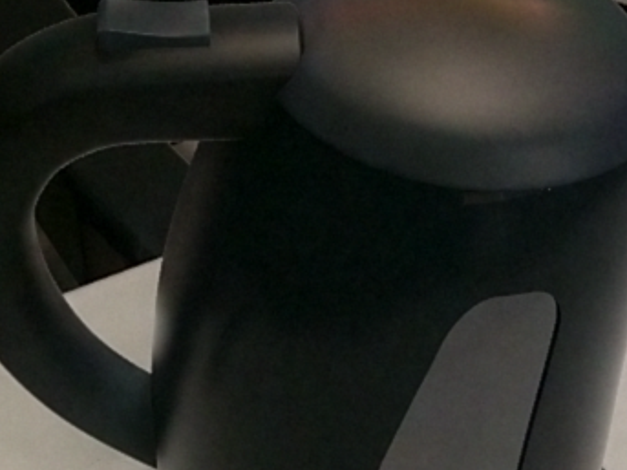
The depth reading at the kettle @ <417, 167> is 31.1 cm.
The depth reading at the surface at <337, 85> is 32.2 cm.
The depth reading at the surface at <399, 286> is 32.4 cm.
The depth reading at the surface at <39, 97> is 32.8 cm.
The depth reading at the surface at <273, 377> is 35.2 cm.
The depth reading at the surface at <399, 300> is 32.6 cm.
